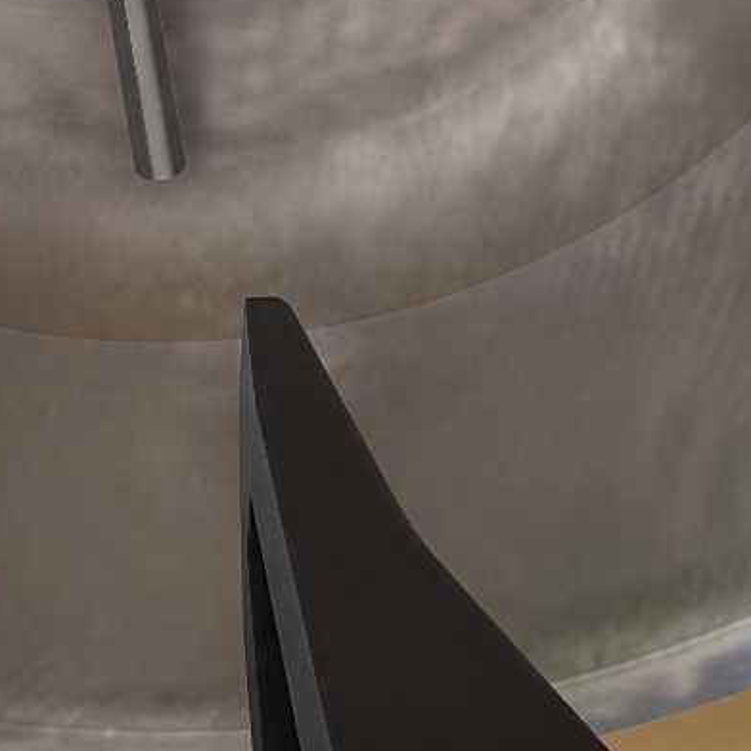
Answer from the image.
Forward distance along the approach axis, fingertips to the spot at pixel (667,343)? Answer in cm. 6.6
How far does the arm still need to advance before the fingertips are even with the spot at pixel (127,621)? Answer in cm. 4.4
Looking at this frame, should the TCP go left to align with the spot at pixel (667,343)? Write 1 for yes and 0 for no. 0
